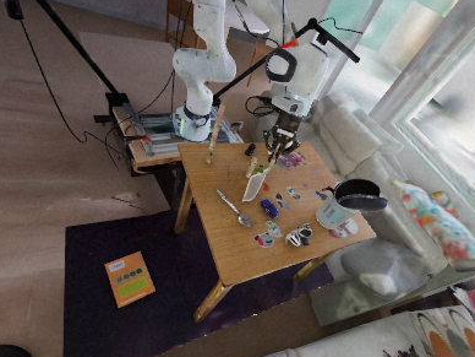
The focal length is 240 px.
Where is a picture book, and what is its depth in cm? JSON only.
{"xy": [121, 274], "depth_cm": 98.1}
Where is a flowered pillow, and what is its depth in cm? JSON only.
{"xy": [445, 232], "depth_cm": 146.6}
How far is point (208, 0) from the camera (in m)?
0.805
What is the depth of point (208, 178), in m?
0.762
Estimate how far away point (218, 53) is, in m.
0.908
